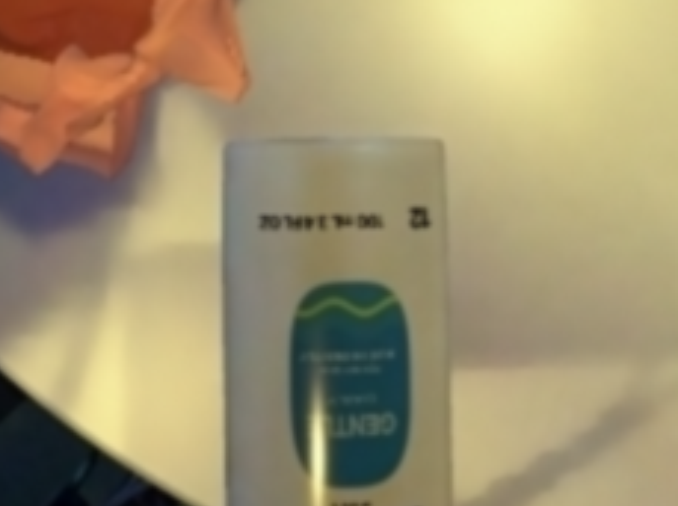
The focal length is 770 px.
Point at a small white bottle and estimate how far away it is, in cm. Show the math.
Location: (374, 427)
Opposite edges: (225, 393), (449, 390)
Size in the image = √((449 − 225)² + (393 − 390)²) = 224 px
True size ≈ 4.3 cm
Distance from the camera = focal length × true size ÷ size in the image = 770 × 4.3 ÷ 224 = 14.8 cm
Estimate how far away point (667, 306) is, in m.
0.316
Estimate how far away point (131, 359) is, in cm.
31.0
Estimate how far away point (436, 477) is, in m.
0.147
